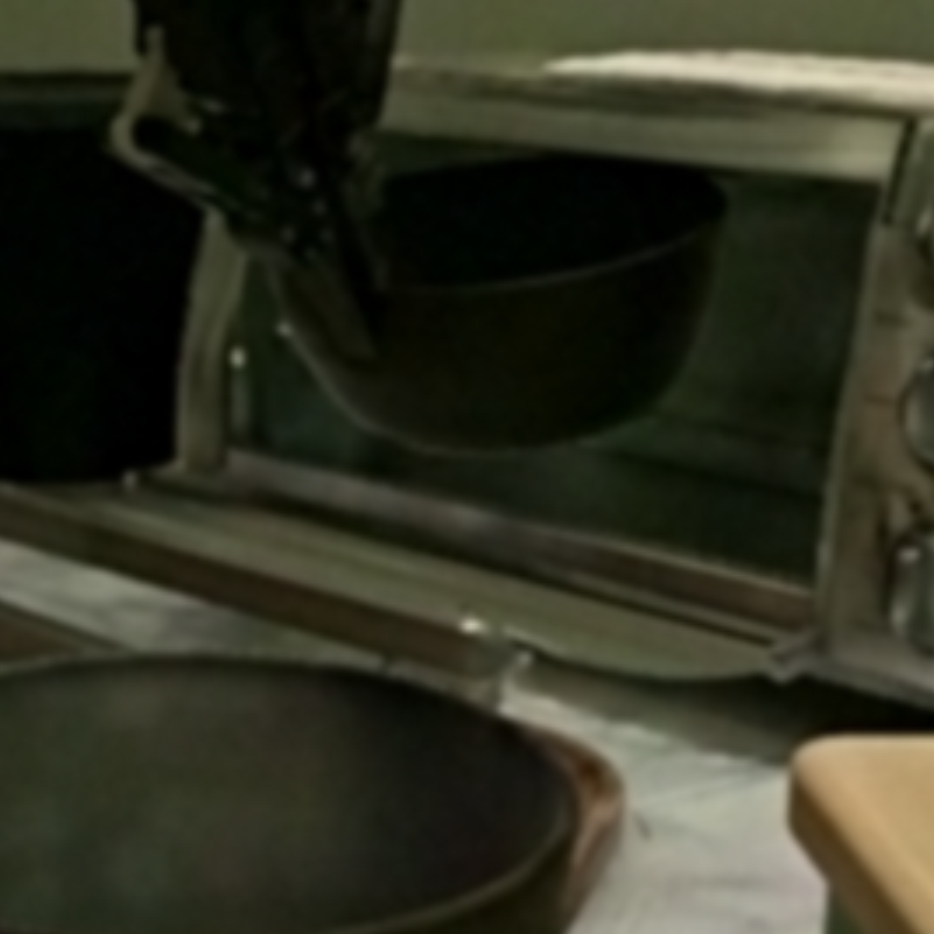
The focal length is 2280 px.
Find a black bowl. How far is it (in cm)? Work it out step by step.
Location: (606, 320)
Edges: (283, 318), (716, 294)
Size in the image = sqrt((716 - 283)**2 + (318 - 294)**2) = 434 px
Actual size ~ 15.0 cm
Distance from the camera = focal length * actual size / size in the image = 2280 * 15.0 / 434 = 78.8 cm
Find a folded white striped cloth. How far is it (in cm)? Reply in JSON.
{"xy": [813, 75], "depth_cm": 80.9}
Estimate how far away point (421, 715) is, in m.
0.30
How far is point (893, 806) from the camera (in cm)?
30.5
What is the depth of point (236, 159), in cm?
70.5
